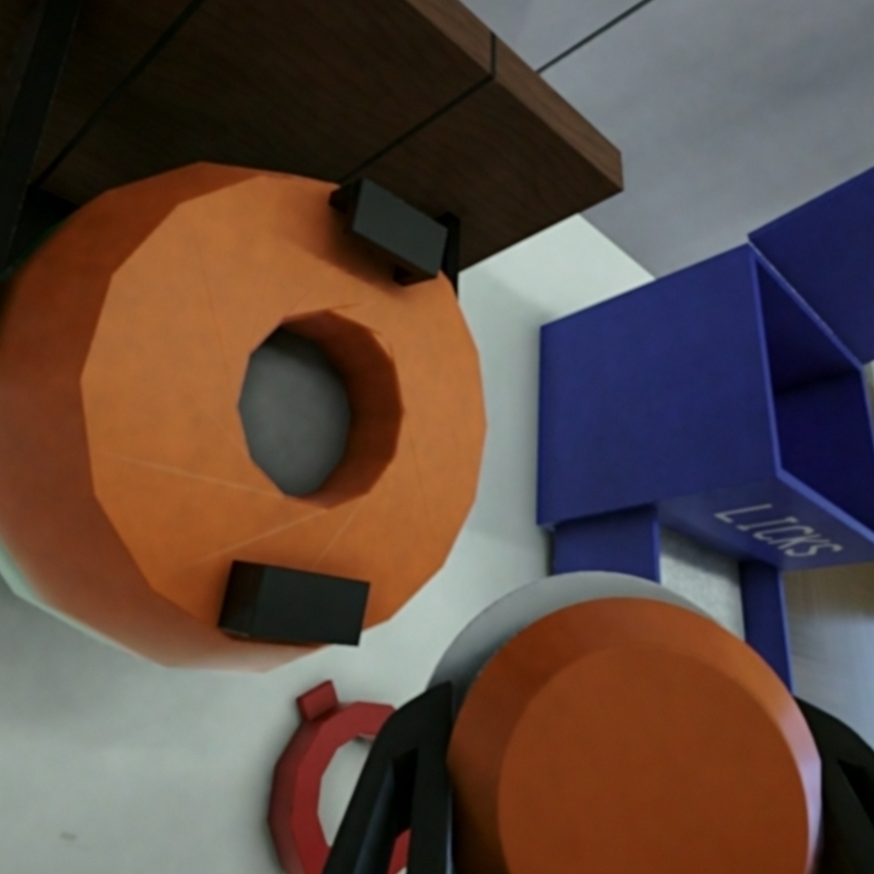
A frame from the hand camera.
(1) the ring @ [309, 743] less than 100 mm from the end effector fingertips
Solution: No.
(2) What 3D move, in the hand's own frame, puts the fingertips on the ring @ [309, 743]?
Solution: 75 mm to the left, 148 mm down and 127 mm forward.
